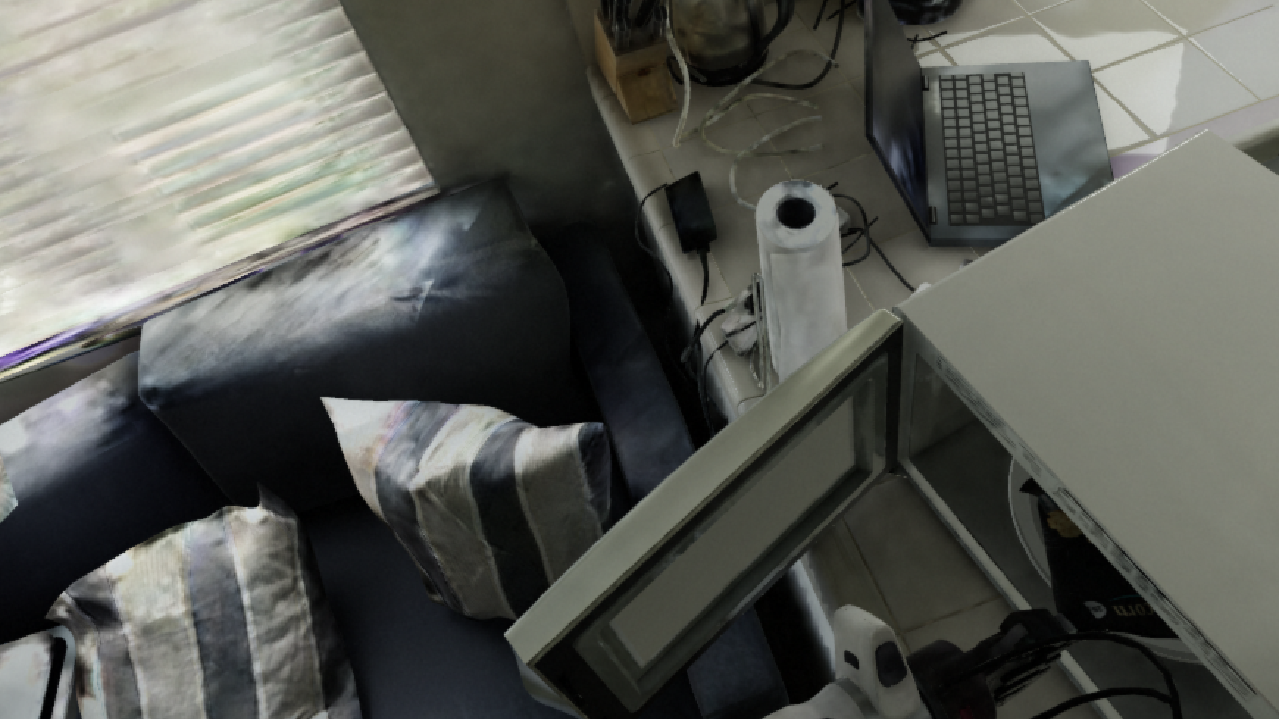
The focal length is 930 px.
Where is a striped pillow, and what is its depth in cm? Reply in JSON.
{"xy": [488, 472], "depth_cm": 128.7}
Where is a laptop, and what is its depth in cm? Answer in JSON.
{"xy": [987, 166], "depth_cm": 125.3}
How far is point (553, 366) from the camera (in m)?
1.610
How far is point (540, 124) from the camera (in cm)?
165.6
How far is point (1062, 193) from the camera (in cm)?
120.4
